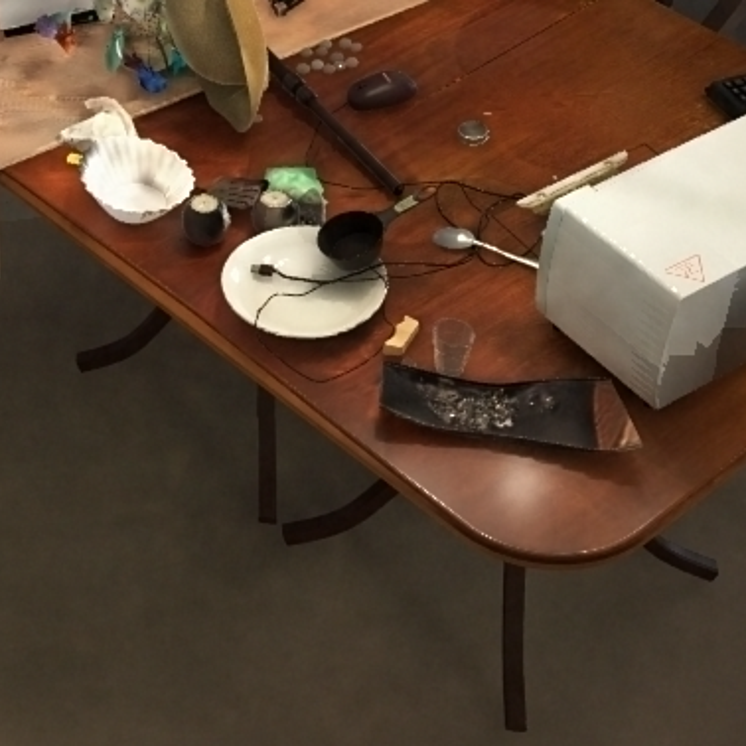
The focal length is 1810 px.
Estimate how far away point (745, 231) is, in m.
2.16
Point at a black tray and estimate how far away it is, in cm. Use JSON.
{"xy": [439, 403], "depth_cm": 225.3}
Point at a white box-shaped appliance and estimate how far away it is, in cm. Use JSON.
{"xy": [668, 308], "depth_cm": 210.7}
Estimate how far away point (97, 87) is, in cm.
275.9
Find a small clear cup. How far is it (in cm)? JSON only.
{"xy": [456, 336], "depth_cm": 229.8}
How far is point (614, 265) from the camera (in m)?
2.16
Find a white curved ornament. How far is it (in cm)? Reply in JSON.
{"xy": [87, 131], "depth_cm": 259.3}
